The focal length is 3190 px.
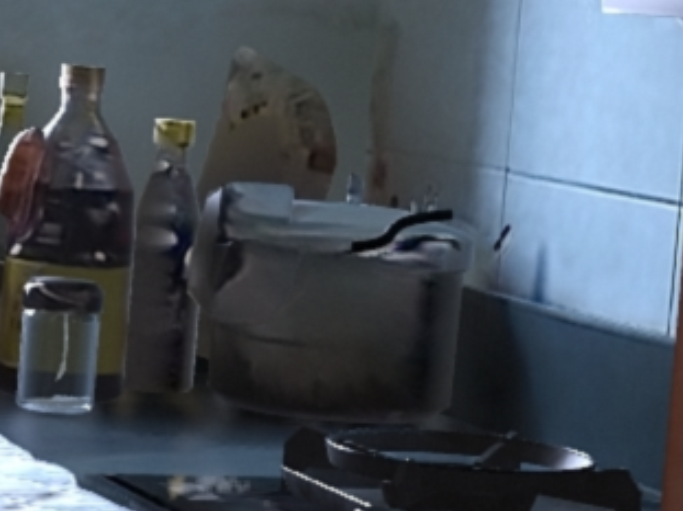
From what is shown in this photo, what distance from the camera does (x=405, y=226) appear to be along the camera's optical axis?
281.8 cm

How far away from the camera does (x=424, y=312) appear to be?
2857 mm

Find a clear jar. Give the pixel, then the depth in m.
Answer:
[69,387], 2.748 m

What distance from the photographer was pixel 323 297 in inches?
111.19

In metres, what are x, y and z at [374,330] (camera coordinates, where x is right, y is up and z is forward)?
(0.029, -0.066, 2.832)

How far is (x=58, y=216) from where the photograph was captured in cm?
280.8

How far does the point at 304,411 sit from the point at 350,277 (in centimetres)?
12.8

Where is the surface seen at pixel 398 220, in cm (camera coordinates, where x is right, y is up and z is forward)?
(5.0, 3.1, 281.7)

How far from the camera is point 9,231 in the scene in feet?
9.322

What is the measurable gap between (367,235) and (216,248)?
13.5 centimetres

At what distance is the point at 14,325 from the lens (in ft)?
9.285

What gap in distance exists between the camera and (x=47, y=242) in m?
2.810

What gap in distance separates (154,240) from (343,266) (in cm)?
21.7

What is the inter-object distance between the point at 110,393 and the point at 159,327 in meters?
0.121

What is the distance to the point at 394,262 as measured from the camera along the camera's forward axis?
2.823 m

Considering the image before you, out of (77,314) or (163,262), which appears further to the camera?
(163,262)

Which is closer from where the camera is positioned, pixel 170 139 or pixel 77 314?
pixel 77 314
